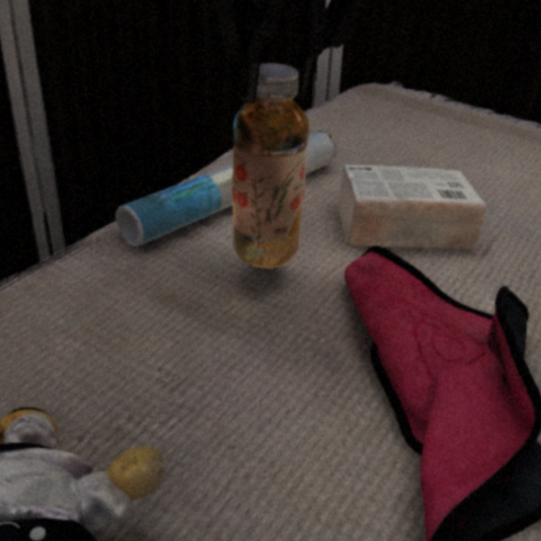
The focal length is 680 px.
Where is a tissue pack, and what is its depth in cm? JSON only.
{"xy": [408, 215], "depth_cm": 70.4}
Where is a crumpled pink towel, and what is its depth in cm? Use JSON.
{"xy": [435, 370], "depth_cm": 52.4}
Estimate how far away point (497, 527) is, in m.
0.442
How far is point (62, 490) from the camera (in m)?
0.373
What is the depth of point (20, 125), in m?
0.995
